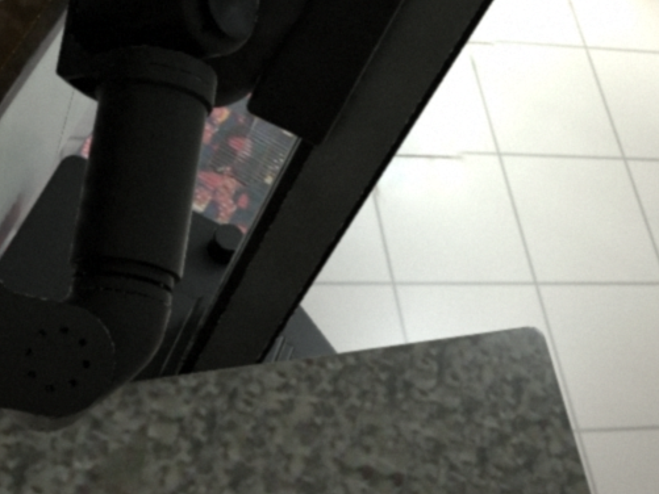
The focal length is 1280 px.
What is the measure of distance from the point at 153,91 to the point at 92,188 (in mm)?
85

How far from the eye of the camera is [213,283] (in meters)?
2.073

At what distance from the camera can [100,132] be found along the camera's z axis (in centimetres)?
95.5

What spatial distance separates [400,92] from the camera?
1.226m

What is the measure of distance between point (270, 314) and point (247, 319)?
0.041 m

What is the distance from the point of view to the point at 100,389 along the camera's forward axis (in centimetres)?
85.9

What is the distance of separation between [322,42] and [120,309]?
0.388 meters

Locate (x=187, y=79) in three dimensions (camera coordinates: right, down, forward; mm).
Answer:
(-107, -126, 960)

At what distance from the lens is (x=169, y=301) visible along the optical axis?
3.104 feet

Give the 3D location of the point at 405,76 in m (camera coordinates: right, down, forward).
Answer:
(0.072, -0.161, 1.208)

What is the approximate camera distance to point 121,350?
91.0 cm

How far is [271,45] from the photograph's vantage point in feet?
3.909

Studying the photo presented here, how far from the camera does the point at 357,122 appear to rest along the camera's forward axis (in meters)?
1.280

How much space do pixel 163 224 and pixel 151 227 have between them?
10 mm

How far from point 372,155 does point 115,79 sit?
41.1 centimetres

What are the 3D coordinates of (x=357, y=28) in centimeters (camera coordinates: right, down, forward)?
(2.5, -19.9, 115.8)

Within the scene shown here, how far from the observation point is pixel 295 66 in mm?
1223
